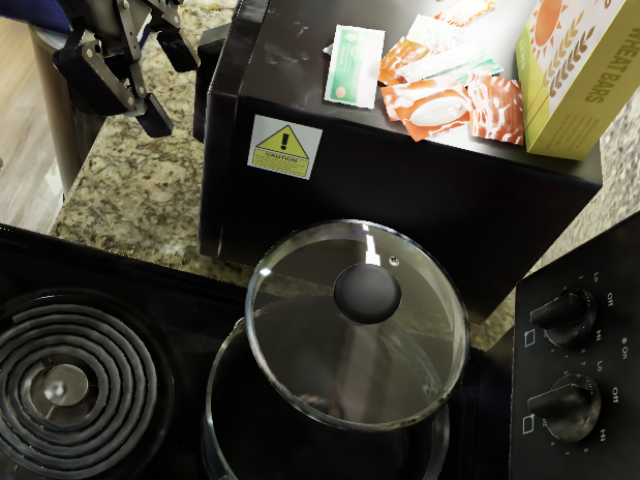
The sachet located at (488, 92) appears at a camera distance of 24.5 inches.
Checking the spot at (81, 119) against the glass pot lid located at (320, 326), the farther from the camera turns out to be the spot at (81, 119).
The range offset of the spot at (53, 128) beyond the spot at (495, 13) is 31.4 inches.
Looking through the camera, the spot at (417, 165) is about 23.9 inches away.
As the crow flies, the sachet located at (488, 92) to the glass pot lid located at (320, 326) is 9.9 inches.
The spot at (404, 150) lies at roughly 23.4 inches from the camera.
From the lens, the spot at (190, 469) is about 24.7 inches away.
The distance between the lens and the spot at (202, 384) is 26.5 inches.
